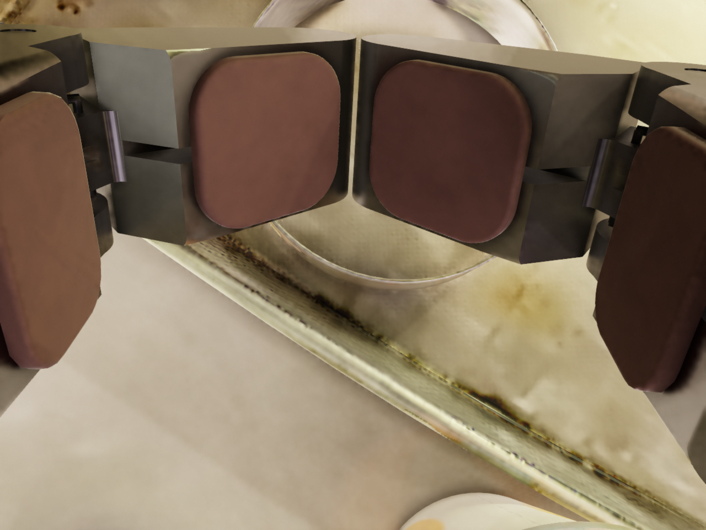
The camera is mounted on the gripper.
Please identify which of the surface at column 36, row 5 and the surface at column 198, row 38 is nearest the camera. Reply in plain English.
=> The surface at column 198, row 38 sits closer.
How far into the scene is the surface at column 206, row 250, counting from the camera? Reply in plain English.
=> About 0.203 m.
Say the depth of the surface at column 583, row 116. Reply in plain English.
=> Around 0.093 m.
